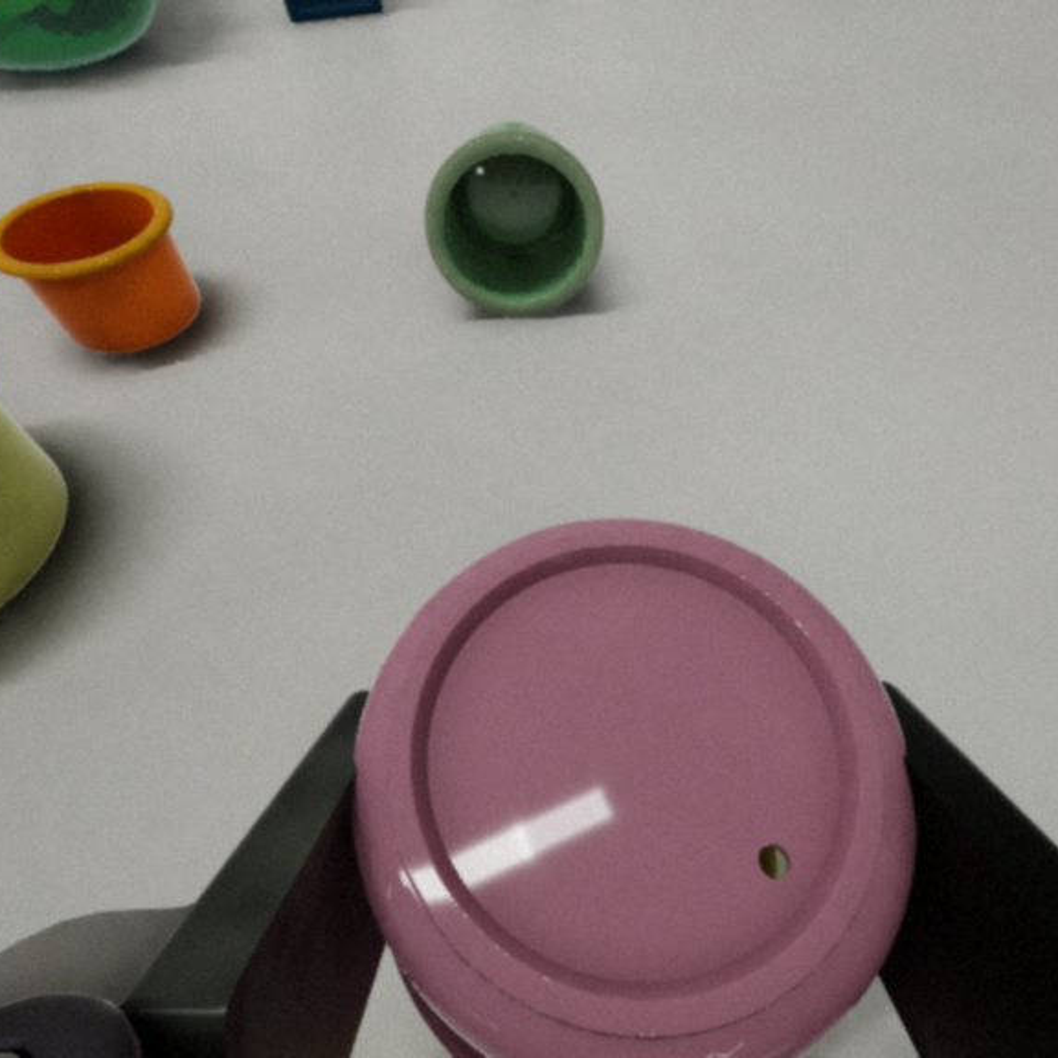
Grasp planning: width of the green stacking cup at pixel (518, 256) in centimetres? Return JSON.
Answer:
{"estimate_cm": 5.4}
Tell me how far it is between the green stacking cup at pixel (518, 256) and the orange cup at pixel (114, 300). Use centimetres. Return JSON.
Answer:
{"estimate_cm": 12.8}
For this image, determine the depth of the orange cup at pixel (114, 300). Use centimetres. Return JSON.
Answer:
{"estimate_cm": 18.8}
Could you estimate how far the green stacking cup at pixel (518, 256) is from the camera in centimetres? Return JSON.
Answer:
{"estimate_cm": 23.5}
